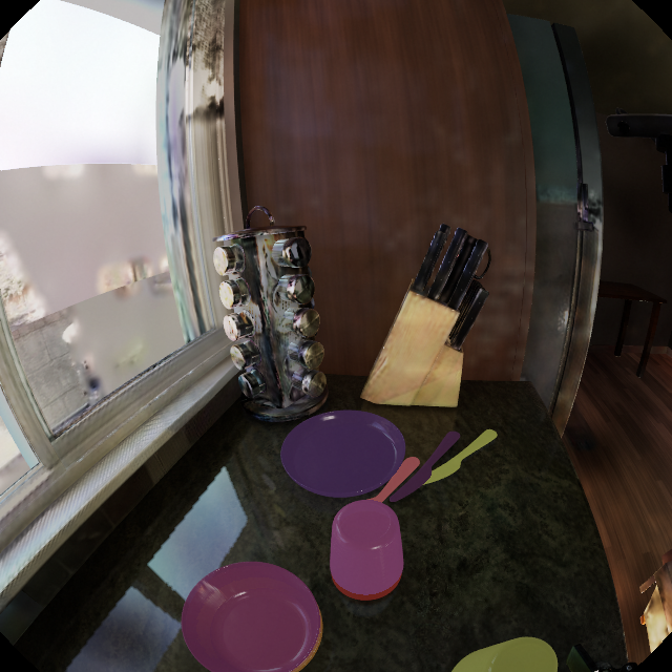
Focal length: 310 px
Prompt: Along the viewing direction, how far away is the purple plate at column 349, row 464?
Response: 42.4 cm

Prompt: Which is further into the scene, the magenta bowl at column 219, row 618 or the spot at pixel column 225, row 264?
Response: the spot at pixel column 225, row 264

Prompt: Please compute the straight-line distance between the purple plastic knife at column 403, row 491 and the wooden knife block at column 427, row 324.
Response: 25.9 cm

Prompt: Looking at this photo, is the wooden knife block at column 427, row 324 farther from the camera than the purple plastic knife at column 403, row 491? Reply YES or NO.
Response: YES

